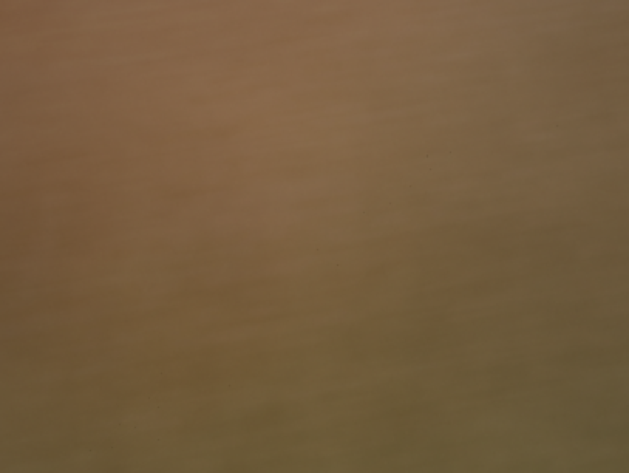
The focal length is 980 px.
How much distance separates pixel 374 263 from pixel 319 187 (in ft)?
0.096

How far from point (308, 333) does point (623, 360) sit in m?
0.094

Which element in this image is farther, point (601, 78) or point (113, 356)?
point (601, 78)

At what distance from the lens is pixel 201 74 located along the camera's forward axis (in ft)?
1.029

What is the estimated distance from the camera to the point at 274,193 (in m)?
0.305

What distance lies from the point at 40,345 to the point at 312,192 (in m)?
0.095

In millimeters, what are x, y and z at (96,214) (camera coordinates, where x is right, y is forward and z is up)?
(-67, 298, 7)

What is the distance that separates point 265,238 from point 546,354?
0.298 feet

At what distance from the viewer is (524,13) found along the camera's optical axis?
329 millimetres

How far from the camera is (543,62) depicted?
32.4 centimetres

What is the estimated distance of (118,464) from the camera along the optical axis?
27.9 centimetres

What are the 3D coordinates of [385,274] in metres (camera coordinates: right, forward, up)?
(0.022, 0.301, -0.011)

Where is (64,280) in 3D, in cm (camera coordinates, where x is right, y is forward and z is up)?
(-7.5, 29.2, -1.3)

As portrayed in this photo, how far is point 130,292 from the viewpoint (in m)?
0.293

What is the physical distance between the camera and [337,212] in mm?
305

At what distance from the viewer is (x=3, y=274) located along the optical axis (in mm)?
291

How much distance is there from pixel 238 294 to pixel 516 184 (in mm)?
94

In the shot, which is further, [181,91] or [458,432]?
[181,91]

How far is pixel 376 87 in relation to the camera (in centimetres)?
31.7

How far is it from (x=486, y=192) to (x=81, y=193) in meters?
0.126

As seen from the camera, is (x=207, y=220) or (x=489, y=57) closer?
(x=207, y=220)
